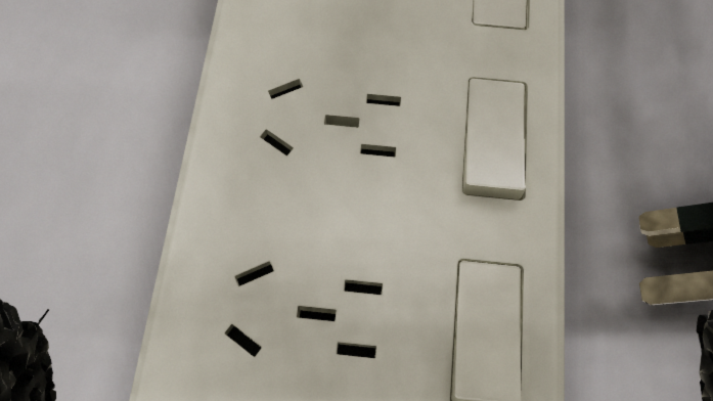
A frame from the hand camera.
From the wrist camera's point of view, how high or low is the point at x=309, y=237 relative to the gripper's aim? Roughly 3 mm up.
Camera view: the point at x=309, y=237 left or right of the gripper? I'd say left.
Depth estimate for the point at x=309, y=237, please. Estimated at 152 mm.
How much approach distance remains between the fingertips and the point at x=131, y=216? Looks like 83 mm.
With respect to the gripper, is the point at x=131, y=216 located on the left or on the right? Going by the photo, left.
